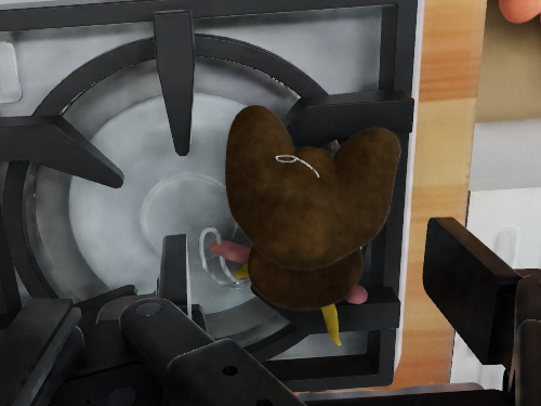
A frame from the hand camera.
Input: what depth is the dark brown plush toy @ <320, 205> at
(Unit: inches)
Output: 5.8 in
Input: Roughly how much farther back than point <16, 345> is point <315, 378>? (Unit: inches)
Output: 4.6 in
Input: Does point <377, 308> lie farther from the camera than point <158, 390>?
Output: yes
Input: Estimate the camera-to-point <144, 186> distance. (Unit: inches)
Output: 7.2 in
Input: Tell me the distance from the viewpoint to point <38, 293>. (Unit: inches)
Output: 7.4 in
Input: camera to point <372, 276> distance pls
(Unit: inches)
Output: 8.3 in
